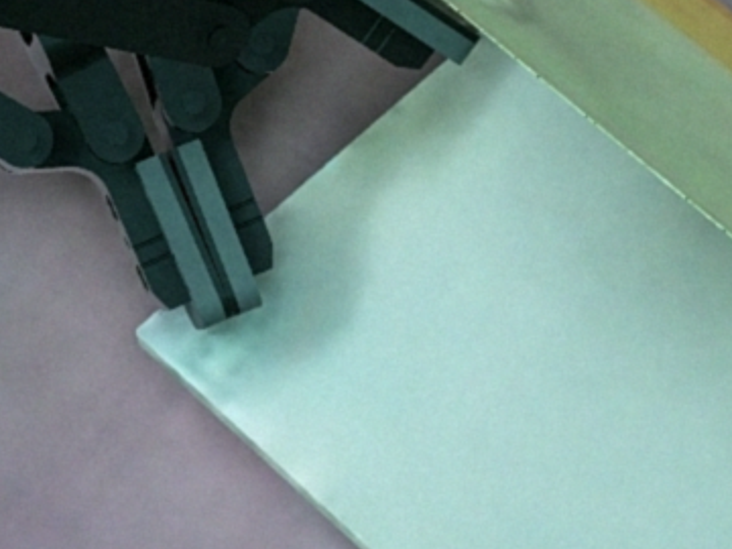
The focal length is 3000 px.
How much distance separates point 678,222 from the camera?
0.659 metres

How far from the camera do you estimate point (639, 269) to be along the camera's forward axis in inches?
25.76

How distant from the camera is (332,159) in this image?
66.9 centimetres

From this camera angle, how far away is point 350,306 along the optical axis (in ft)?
2.140

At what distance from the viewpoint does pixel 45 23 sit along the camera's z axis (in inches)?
20.18

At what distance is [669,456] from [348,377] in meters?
0.071

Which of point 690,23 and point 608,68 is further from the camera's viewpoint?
point 690,23

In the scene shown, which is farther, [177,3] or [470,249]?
[470,249]

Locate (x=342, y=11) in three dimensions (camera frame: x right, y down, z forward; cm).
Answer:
(-0.4, -4.8, 54.6)

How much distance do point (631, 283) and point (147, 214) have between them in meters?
0.107

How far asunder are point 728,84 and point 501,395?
0.272ft

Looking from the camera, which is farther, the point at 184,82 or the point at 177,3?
the point at 184,82

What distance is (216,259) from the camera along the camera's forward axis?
2.055 feet

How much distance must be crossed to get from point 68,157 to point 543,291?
0.108m

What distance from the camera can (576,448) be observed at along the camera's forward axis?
25.02 inches

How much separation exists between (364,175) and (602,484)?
9.0 centimetres

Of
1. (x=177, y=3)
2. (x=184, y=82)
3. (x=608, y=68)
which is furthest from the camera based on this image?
(x=184, y=82)

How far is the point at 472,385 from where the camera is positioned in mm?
643

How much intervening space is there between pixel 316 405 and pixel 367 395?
0.036ft

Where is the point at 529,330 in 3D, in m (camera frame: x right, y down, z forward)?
(0.035, 0.012, 0.648)

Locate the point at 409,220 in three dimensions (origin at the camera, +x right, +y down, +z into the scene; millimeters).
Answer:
(10, -12, 662)

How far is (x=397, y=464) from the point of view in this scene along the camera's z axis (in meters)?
0.635

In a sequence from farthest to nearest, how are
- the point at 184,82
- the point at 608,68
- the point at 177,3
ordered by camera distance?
the point at 184,82 → the point at 608,68 → the point at 177,3
